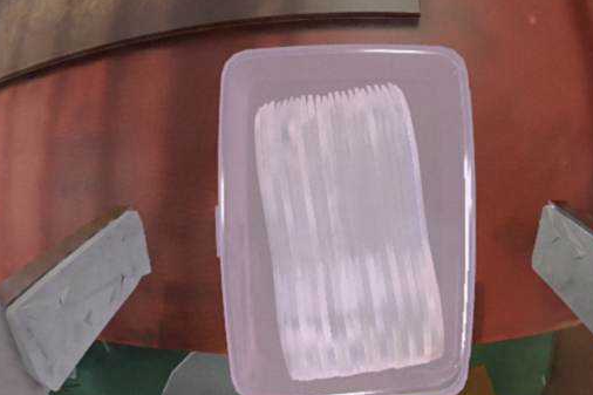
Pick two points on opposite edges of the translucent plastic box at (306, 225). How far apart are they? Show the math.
Real span ≈ 5.8 cm
Edges: (215, 225), (475, 225)
Span in pixels = 475 − 215 = 260 px
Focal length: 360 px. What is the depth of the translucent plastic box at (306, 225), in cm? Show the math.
Distance = focal length × real span ÷ span in pixels = 360 × 5.8 ÷ 260 = 8.0 cm
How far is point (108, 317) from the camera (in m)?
0.054
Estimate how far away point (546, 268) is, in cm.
6.5
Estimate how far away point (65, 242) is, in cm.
5.0
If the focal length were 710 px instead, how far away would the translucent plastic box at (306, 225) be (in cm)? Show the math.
Distance = focal length × real span ÷ span in pixels = 710 × 5.8 ÷ 260 = 15.8 cm
